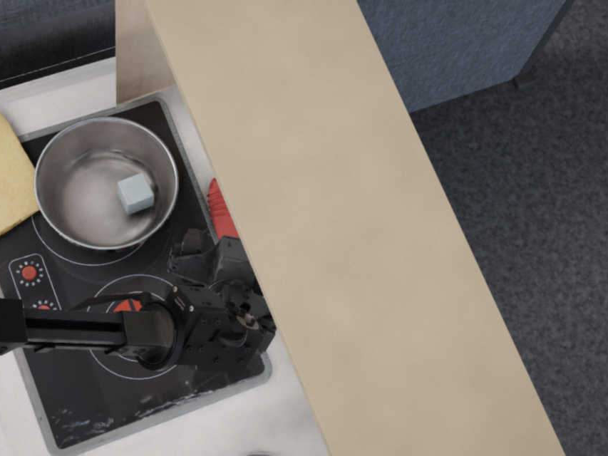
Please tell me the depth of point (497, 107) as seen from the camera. 76.6 inches
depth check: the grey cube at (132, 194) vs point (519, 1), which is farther point (519, 1)
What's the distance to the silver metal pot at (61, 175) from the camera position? 44.5 inches
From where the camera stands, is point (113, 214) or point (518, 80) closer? point (113, 214)
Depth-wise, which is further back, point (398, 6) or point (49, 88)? point (398, 6)
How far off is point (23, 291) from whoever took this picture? 43.2 inches
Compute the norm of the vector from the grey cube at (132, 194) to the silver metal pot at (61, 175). 2.7 inches
